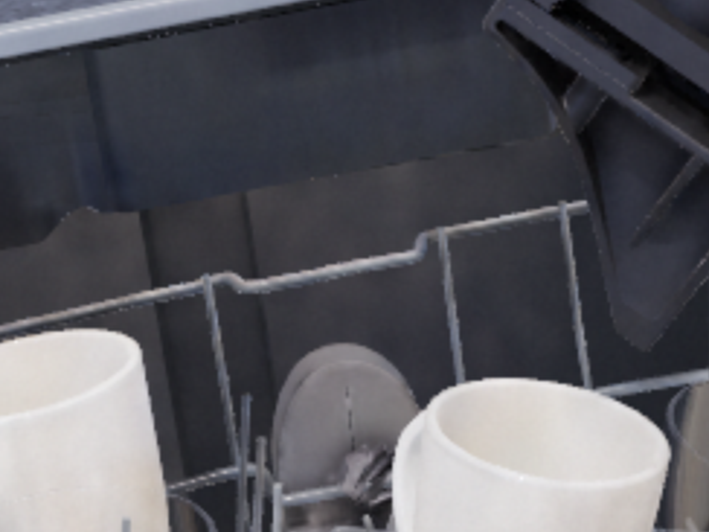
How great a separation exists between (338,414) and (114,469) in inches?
4.98

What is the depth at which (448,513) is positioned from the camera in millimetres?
1127

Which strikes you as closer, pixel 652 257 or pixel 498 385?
pixel 652 257

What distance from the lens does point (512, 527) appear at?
1.11 meters

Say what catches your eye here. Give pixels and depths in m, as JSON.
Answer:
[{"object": "dishwasher rack", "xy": [326, 498], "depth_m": 1.305}]

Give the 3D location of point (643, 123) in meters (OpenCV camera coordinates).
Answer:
(0.087, -0.043, 1.040)

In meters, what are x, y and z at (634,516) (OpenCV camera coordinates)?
(0.092, 0.082, 1.125)

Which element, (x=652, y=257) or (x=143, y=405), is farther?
(x=143, y=405)

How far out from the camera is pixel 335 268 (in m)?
1.28

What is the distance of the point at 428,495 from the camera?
1.14m

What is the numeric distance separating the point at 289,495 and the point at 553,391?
161 mm

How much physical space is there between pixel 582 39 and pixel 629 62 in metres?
0.02

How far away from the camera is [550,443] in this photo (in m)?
1.19

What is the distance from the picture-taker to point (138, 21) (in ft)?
3.77

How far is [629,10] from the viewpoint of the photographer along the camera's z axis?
39.90 inches

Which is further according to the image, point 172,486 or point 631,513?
point 172,486

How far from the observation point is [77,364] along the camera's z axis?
4.137 feet

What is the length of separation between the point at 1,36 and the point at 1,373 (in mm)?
166
